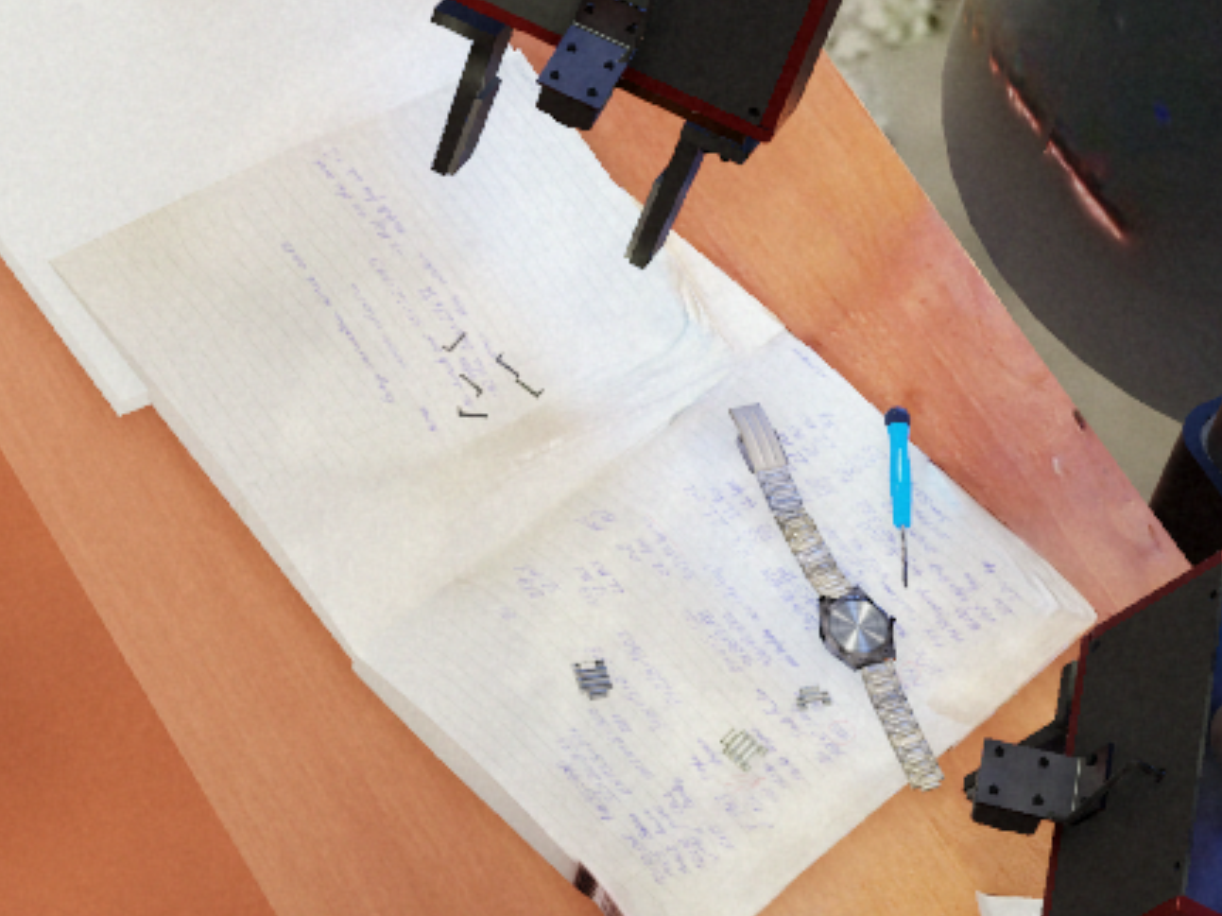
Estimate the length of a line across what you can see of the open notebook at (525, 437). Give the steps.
True size ~ 37.6 cm
Opposite edges: (256, 164), (886, 802)
Size in pixels = sqrt((886 - 256)**2 + (802 - 164)**2) = 897 px
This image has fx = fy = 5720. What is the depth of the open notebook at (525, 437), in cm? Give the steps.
Depth = focal length * true size / size in pixels = 5720 * 37.6 / 897 = 239.8 cm
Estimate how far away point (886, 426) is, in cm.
234.8
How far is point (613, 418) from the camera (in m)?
2.341
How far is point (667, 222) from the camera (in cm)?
226.4
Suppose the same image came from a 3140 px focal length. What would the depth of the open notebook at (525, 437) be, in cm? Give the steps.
Depth = focal length * true size / size in pixels = 3140 * 37.6 / 897 = 131.6 cm
